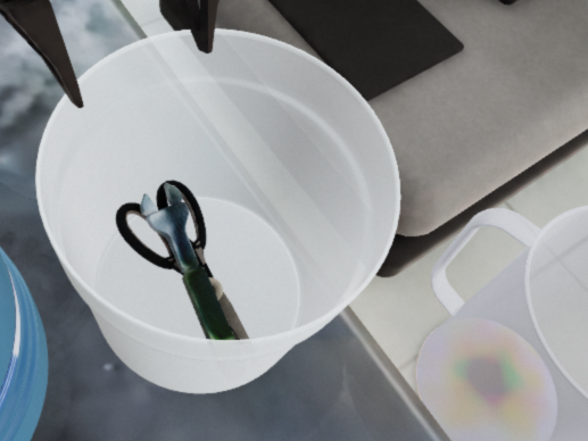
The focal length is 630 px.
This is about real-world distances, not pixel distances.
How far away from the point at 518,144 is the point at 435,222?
0.125 metres

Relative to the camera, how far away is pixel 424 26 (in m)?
0.714

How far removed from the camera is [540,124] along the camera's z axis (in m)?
0.694

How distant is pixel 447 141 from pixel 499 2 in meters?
0.225

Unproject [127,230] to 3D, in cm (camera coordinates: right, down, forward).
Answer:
(-16.3, 0.9, 60.1)

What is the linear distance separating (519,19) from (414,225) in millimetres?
297

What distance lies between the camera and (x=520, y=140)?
680 mm

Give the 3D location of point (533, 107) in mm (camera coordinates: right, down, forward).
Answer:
(250, -121, 698)

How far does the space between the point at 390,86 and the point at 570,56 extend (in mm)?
226

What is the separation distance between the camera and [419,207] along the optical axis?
631 mm

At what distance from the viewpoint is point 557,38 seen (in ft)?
2.474

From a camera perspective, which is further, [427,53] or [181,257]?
[427,53]

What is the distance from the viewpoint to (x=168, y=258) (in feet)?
1.985

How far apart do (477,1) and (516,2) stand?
0.161 ft

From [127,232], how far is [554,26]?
54.2 centimetres

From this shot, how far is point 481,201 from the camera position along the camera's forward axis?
74.2 cm

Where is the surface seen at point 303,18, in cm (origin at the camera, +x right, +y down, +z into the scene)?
(0.9, -22.2, 68.6)

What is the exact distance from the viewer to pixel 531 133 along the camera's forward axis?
0.687 metres

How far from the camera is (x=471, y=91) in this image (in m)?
0.692
